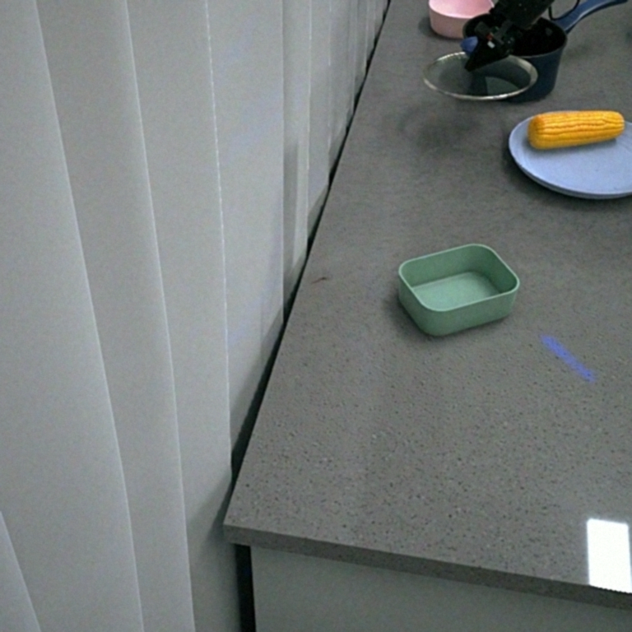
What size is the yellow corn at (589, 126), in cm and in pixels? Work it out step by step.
True size ≈ 14.6 cm
Opposite edges: (527, 132), (623, 124)
Size in the image = √((623 − 527)² + (132 − 124)²) = 96 px
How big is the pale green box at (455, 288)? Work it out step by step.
True size ≈ 13.9 cm
Opposite edges: (402, 304), (513, 272)
Size in the image = √((513 − 402)² + (304 − 272)²) = 116 px
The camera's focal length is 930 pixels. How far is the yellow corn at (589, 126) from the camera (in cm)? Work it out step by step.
Distance = focal length × true size ÷ size in the image = 930 × 14.6 ÷ 96 = 141.4 cm
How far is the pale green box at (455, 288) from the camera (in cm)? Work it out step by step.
Distance = focal length × true size ÷ size in the image = 930 × 13.9 ÷ 116 = 111.4 cm
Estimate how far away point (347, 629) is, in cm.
102.9
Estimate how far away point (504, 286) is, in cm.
114.8
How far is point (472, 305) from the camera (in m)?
1.086
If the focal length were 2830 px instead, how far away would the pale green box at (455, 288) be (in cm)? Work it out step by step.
Distance = focal length × true size ÷ size in the image = 2830 × 13.9 ÷ 116 = 339.1 cm
